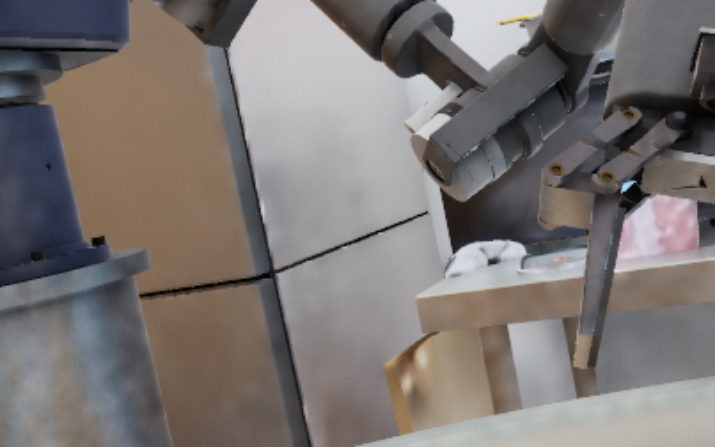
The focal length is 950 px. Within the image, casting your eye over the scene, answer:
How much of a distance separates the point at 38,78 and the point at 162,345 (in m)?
0.865

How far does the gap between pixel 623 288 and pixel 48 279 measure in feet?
2.845

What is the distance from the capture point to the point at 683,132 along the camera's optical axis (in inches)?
15.34

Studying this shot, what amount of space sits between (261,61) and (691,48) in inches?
44.81

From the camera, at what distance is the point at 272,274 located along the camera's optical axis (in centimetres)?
143.8

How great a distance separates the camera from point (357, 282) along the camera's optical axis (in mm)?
1684

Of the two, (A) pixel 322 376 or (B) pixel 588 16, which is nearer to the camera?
(B) pixel 588 16

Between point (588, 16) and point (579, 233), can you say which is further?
point (579, 233)

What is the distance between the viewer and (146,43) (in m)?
1.404

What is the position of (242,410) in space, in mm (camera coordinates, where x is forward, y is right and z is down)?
(1431, -176, 285)

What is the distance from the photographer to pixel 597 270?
35.4 centimetres

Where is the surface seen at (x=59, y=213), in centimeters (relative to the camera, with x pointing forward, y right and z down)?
(65.1, -20.7, -0.7)

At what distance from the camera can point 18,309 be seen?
601 millimetres

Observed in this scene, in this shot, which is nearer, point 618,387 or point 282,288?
point 282,288

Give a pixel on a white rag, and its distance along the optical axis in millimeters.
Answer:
(485,252), 1544 millimeters

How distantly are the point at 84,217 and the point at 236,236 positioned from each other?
0.284 m

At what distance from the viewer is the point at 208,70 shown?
4.487ft

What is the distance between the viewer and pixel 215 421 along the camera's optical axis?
1.454m
